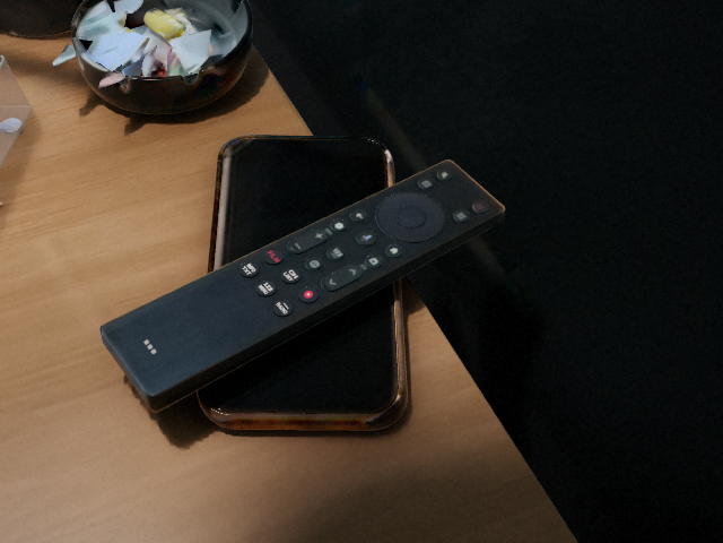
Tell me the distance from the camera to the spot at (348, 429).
449 millimeters.
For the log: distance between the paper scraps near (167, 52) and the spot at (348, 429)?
roughly 241 millimeters
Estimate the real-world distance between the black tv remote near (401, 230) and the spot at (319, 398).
I'd say 86 millimeters.
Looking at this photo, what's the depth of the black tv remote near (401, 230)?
Roughly 491 millimeters.
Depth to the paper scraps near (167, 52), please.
The depth is 584 millimeters.
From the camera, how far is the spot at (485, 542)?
The depth is 422 millimeters.
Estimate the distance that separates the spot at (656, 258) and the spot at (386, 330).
The distance is about 173 millimeters.
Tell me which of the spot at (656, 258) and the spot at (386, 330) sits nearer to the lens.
the spot at (386, 330)
